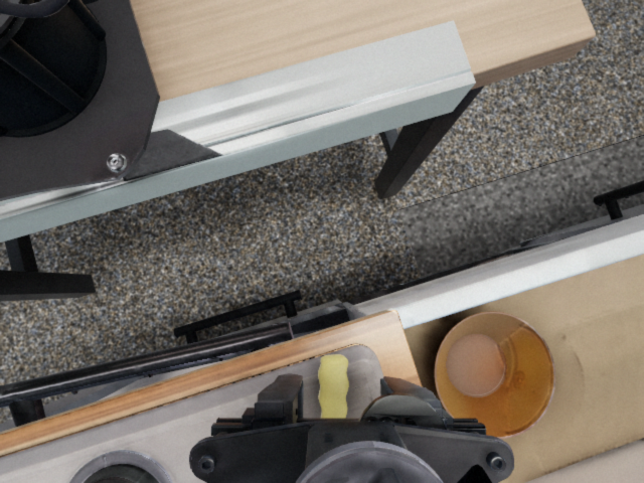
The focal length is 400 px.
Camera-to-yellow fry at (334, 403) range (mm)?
196 millimeters
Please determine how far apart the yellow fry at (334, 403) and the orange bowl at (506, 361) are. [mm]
179 millimeters
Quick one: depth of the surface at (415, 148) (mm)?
485 millimeters
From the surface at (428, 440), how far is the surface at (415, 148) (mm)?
405 millimeters
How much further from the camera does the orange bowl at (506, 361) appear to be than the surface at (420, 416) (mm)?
174 millimeters
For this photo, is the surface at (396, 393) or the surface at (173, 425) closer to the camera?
The surface at (396, 393)
